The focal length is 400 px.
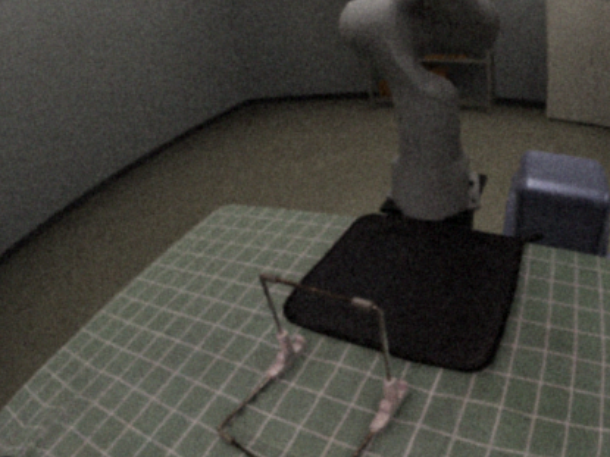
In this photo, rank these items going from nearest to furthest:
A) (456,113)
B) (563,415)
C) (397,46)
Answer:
(563,415) < (397,46) < (456,113)

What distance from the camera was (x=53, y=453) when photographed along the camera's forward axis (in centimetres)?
39.4

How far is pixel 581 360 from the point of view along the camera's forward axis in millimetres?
377

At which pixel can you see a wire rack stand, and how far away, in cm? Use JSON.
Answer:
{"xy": [394, 391], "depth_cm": 36.7}

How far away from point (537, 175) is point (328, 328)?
542 mm

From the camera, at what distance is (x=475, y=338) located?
1.445 feet

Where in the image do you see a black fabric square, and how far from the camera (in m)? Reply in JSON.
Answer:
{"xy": [460, 297], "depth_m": 0.499}

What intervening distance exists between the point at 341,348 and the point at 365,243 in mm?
226

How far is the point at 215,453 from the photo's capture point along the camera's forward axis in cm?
37.7

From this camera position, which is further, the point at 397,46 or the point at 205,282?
the point at 205,282

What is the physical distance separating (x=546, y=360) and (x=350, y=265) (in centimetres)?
31.8

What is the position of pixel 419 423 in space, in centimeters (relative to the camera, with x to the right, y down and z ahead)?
(11.7, 19.6, 36.3)

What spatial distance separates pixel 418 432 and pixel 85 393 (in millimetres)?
440

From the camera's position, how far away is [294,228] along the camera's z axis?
75.2cm

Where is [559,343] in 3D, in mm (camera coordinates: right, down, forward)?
(309, 130, 406)

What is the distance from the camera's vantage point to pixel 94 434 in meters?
0.42

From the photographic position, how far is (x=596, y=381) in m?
0.35

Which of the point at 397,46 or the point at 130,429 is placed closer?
the point at 130,429

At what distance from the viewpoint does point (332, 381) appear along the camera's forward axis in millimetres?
436
